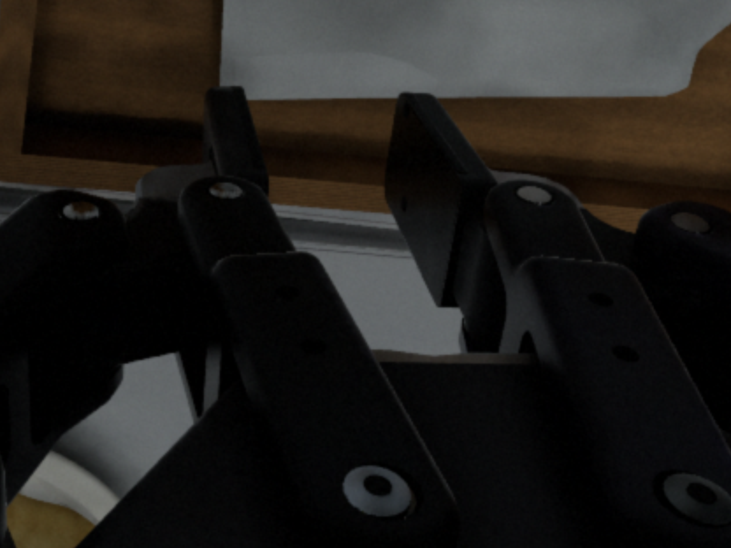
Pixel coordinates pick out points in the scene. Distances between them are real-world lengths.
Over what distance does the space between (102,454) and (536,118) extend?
0.17 meters

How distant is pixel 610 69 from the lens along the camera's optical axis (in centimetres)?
25.9

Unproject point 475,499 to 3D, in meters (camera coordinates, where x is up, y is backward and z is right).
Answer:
(-0.019, -0.090, 0.009)

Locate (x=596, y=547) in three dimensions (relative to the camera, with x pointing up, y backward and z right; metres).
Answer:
(-0.021, -0.088, 0.018)

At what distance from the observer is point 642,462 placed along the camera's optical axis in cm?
8.8

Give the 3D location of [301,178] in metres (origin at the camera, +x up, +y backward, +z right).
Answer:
(0.024, -0.242, -0.016)

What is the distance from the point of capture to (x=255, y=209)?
12.2 cm

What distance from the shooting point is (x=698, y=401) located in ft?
0.32

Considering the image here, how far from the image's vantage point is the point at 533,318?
0.11m

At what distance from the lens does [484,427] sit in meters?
0.10

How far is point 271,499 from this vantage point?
0.283ft

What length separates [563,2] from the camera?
243 millimetres

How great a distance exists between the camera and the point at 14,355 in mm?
101

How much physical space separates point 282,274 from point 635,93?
0.625 ft
